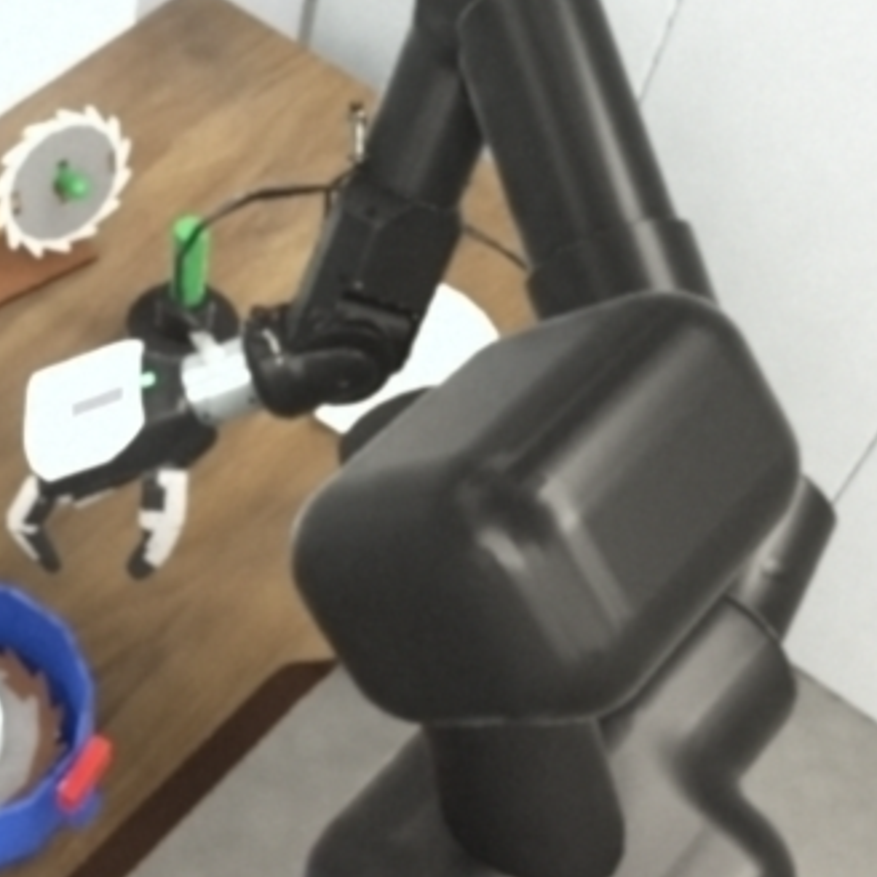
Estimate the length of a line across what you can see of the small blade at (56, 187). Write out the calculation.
Real size ~ 12.1 cm
Opposite edges: (13, 245), (104, 124)
Apparent size = sqrt((104 - 13)**2 + (245 - 124)**2) = 151 px
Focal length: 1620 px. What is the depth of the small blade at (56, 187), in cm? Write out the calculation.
Depth = focal length * real size / apparent size = 1620 * 12.1 / 151 = 129.8 cm
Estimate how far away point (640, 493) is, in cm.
48.0
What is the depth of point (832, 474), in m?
1.874
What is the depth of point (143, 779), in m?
1.132
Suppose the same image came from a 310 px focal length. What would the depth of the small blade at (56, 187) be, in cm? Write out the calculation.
Depth = focal length * real size / apparent size = 310 * 12.1 / 151 = 24.8 cm
